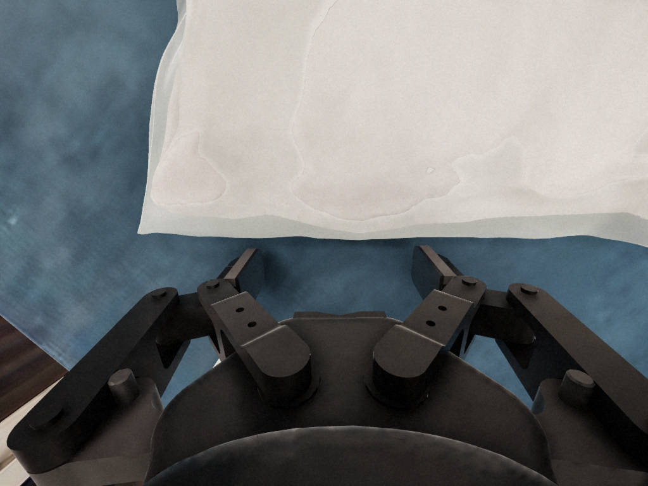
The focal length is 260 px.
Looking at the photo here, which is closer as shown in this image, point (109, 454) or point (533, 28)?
point (109, 454)

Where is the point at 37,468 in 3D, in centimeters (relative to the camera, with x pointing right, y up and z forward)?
(-5.7, -4.5, 5.2)

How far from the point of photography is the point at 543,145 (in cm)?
10.6

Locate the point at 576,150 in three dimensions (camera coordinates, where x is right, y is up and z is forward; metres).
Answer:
(0.105, 0.039, 0.108)

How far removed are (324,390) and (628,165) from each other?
149mm

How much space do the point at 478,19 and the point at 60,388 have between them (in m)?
0.165

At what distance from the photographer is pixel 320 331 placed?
0.258 feet

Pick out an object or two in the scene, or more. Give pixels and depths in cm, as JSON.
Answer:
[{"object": "white plastic bag", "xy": [230, 94], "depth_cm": 9.6}]

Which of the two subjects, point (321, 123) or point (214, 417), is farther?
point (321, 123)

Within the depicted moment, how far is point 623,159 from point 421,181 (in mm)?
83

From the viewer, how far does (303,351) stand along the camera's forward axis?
0.060 metres

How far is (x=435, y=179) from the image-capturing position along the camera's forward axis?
107 mm

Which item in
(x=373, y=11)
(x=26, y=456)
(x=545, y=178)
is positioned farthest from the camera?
(x=545, y=178)

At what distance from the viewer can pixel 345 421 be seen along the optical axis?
0.053 metres

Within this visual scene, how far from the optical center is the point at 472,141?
0.101 meters

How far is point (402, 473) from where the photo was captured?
0.076 feet

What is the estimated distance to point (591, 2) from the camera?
0.091 meters

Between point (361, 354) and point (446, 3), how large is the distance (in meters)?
0.120
